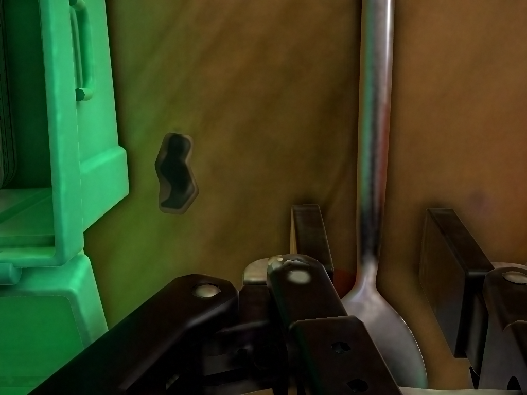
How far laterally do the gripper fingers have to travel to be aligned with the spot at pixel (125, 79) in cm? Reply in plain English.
To be in line with the spot at pixel (125, 79), the fingertips should slide 6.5 cm left.
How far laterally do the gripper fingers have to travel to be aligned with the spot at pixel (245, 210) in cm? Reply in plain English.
To be in line with the spot at pixel (245, 210), the fingertips should slide 3.3 cm left.
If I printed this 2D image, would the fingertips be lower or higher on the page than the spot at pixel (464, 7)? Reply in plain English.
In the 2D image, the fingertips appear lower than the spot at pixel (464, 7).
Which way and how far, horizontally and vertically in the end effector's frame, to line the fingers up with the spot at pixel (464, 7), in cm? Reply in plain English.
In the gripper frame, pointing the fingers straight at the spot at pixel (464, 7) calls for a shift of 2.4 cm right and 5.9 cm up.
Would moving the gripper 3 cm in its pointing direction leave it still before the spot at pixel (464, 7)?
Nope.
